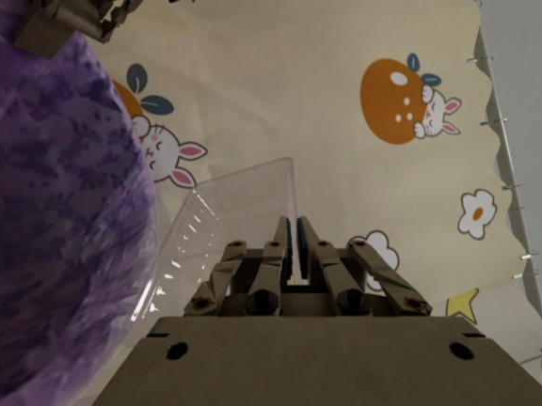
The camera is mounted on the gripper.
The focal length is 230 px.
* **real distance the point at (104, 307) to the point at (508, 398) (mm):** 238
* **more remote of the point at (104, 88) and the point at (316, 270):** point at (104, 88)
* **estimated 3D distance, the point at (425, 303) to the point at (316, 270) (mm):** 48
